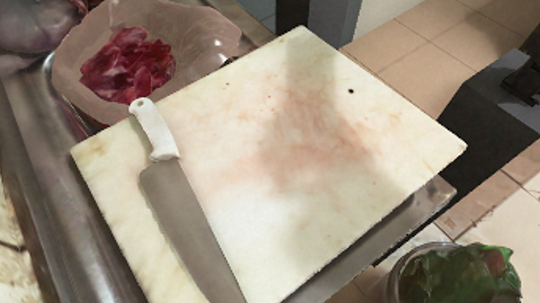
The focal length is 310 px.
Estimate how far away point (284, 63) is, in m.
0.561
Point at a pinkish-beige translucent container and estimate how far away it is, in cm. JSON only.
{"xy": [165, 21], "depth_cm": 67.3}
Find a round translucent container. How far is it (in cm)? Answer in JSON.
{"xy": [424, 284], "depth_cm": 85.5}
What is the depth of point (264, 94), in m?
0.527
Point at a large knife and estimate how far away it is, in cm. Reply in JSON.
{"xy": [222, 295], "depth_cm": 36.8}
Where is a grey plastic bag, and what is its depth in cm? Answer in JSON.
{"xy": [24, 5], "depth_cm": 60.5}
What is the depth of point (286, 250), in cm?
39.4
